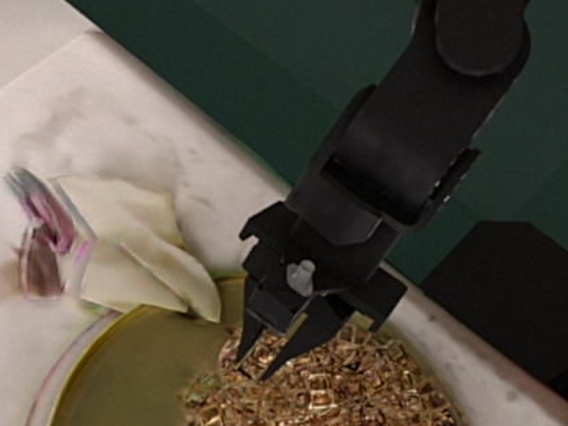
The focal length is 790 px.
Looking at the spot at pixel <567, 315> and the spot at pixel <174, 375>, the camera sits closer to the spot at pixel <174, 375>.
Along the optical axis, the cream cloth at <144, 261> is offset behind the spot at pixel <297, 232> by 15.6 centimeters.
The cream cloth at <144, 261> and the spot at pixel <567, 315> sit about 90.8 centimeters from each other.
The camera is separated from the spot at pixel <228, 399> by 61.2 centimeters.
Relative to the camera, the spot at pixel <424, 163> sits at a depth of 44.8 centimeters.
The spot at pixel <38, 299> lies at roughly 62.2 centimeters from the camera.
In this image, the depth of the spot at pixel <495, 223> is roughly 141.8 centimeters.
